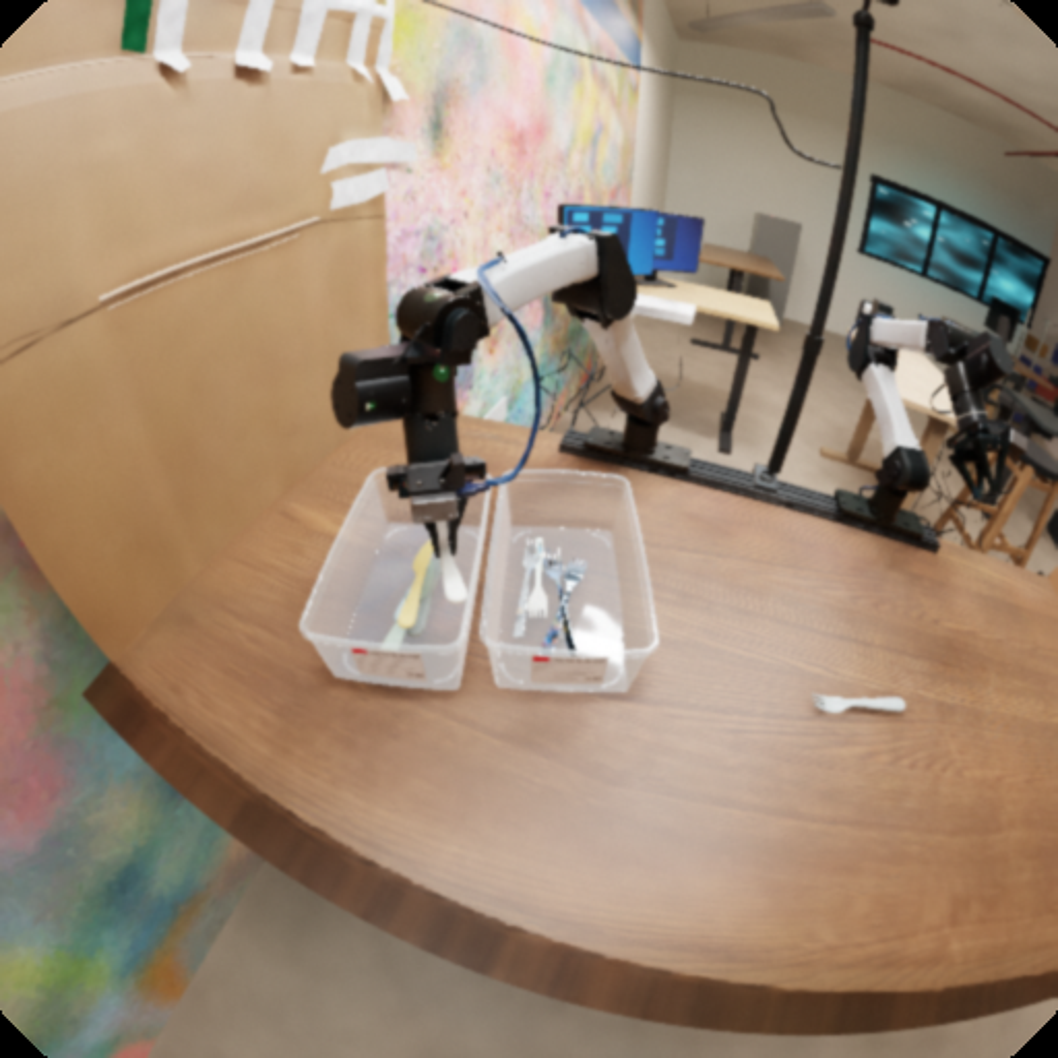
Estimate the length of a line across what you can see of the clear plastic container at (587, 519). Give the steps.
Real size: about 18.4 cm
Opposite edges: (486, 580), (648, 580)
Size in the image = 648 - 486 = 162 px
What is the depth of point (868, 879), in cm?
34.2
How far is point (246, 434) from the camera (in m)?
0.689
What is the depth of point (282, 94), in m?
0.468
